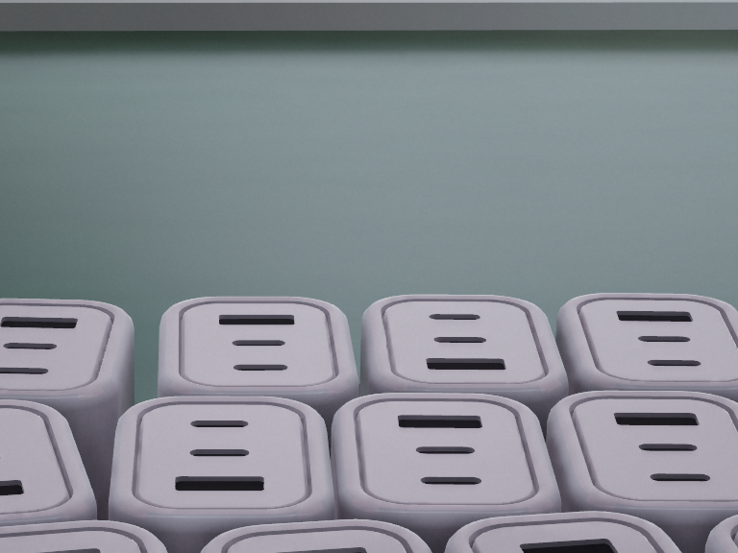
Let me know the depth of point column 406, row 461.

35.2 cm

Let me know the depth of point column 406, row 491.

34.3 cm

Let me know the depth of point column 382, row 358.

39.0 cm

Let me know the depth of point column 436, row 448.

35.8 cm

